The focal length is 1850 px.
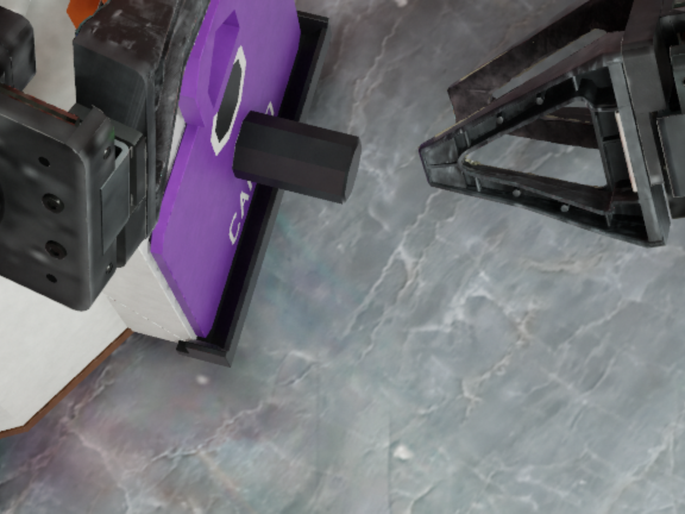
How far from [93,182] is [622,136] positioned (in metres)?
0.196

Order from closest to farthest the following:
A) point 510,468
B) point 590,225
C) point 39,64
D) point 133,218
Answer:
1. point 133,218
2. point 39,64
3. point 590,225
4. point 510,468

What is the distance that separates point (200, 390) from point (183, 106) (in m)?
0.167

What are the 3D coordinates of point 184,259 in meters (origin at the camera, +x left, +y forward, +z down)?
(0.051, 0.596, 0.001)

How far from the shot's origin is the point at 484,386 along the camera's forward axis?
0.683 m

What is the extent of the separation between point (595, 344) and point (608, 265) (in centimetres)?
3.1

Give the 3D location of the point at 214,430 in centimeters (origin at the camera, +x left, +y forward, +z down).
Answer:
(4.7, 68.5, 6.4)

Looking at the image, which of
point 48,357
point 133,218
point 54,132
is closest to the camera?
point 54,132

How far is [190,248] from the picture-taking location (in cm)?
60.0

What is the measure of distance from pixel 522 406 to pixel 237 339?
0.353ft

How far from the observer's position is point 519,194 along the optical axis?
0.587 m

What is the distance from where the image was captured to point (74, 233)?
434 millimetres

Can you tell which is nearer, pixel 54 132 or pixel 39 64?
pixel 54 132

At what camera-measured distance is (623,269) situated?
2.272 ft

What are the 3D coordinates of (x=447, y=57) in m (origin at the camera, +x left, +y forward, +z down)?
(-0.041, 0.722, -0.078)

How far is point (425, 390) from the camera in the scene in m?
0.684

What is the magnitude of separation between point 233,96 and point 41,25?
0.083 m

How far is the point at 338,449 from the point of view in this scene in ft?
2.230

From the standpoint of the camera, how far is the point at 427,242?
70.1cm

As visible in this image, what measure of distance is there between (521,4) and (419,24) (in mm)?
41

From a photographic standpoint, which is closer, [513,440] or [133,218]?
[133,218]

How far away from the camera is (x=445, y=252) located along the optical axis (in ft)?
2.293
